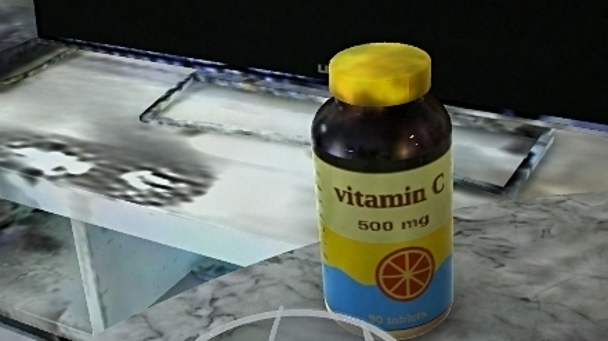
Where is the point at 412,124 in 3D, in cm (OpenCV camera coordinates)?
(5.7, -2.4, 47.8)

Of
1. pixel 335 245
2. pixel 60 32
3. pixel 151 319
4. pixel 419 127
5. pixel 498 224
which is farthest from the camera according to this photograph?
pixel 60 32

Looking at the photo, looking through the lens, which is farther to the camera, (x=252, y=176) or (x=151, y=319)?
(x=252, y=176)

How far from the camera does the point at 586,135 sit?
103.5 centimetres

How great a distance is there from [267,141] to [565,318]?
57.1 cm

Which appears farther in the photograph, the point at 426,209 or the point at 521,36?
the point at 521,36

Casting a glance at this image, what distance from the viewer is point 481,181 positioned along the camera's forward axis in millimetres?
940

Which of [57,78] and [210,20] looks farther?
[57,78]

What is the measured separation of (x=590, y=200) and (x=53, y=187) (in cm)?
59.6

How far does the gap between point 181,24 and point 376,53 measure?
0.690 metres

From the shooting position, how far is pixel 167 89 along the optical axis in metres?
1.216

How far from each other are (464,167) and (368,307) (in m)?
0.493

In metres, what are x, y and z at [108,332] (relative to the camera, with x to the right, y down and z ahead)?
(-0.117, 0.097, 0.552)

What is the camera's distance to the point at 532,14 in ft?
3.054

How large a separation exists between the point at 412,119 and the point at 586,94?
513mm

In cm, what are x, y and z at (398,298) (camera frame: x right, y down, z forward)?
(5.3, 7.1, 51.3)

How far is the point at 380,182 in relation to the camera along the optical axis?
1.573ft

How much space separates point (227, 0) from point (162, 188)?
0.263 meters

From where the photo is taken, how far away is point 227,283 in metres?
0.589

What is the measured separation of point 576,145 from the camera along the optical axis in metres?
1.016

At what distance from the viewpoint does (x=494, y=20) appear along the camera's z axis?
3.126ft

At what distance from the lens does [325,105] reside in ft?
1.653

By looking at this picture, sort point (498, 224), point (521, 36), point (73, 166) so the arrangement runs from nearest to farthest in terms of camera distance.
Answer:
point (498, 224) < point (521, 36) < point (73, 166)
